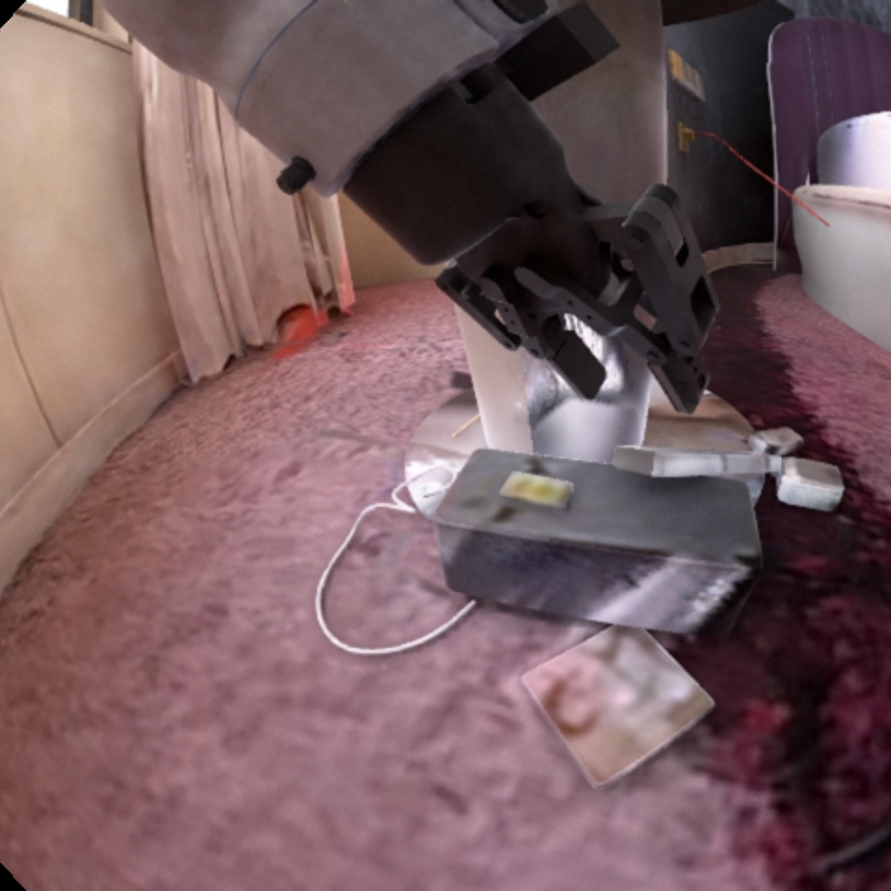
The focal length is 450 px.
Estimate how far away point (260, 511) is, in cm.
42.3
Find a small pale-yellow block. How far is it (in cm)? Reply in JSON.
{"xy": [557, 494], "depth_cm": 26.6}
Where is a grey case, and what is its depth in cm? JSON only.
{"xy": [537, 554], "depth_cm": 24.7}
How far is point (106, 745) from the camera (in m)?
0.18
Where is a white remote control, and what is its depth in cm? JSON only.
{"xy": [639, 457], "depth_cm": 24.8}
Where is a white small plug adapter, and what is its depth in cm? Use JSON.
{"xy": [817, 492], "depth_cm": 32.0}
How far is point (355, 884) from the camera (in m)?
0.14
